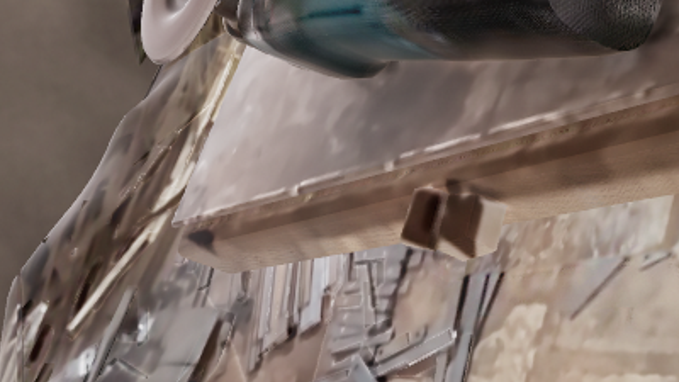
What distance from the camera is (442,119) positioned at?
0.36 meters

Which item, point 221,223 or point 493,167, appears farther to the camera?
point 221,223

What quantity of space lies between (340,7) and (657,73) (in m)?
0.13

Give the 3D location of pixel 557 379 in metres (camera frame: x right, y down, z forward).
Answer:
(0.300, 0.260, 1.275)

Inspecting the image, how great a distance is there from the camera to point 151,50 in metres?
0.43

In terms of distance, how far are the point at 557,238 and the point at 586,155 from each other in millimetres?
1141

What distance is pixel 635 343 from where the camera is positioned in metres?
1.19

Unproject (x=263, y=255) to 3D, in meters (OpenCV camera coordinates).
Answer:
(-0.042, 0.037, 0.541)

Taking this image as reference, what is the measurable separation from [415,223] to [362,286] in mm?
1432

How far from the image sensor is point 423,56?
1.158 feet

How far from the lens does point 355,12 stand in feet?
1.13

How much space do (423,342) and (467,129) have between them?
1.25 m

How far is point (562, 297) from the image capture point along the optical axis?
4.409 ft

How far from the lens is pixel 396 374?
156.9cm

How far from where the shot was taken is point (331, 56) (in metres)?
0.40

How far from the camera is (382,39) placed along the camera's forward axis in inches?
13.64

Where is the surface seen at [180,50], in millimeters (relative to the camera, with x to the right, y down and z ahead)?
(-66, -59, 402)

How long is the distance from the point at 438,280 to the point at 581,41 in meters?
1.35

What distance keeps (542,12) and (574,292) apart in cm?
112.1
